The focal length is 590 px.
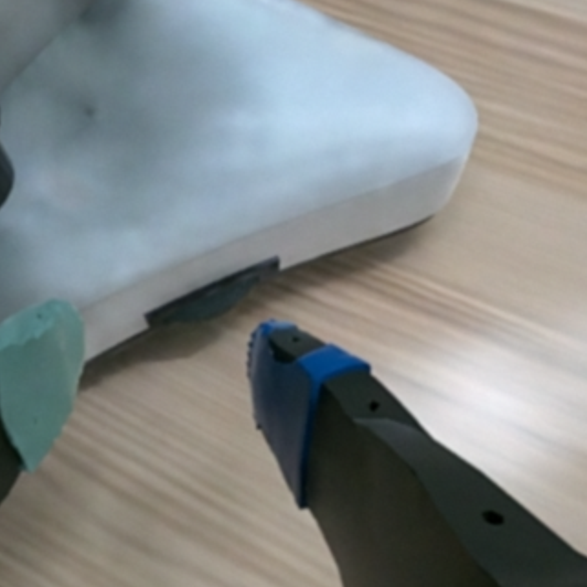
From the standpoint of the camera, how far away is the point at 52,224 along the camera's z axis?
0.140m

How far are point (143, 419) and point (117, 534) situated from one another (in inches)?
1.36

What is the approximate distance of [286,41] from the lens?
17.4cm

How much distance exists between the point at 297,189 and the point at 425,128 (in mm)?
37

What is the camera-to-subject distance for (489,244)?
205 millimetres

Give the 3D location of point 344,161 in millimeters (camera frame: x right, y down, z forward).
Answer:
(12, -34, 161)

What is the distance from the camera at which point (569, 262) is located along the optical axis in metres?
0.203

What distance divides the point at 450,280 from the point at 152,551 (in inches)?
4.93

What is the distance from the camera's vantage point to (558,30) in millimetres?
248

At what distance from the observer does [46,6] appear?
0.141 metres

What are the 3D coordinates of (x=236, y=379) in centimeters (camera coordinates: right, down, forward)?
(-1.9, 2.8, 18.1)

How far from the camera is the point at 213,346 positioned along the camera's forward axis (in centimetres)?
18.6

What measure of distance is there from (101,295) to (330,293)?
0.079m

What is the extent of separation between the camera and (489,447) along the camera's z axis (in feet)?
0.574

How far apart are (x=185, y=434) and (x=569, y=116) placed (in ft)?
0.578

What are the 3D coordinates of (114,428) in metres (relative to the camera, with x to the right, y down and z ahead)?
(-0.056, 0.042, 0.173)

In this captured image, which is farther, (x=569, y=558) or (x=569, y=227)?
(x=569, y=227)

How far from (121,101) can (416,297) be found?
0.107 metres

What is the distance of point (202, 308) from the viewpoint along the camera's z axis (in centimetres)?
16.8
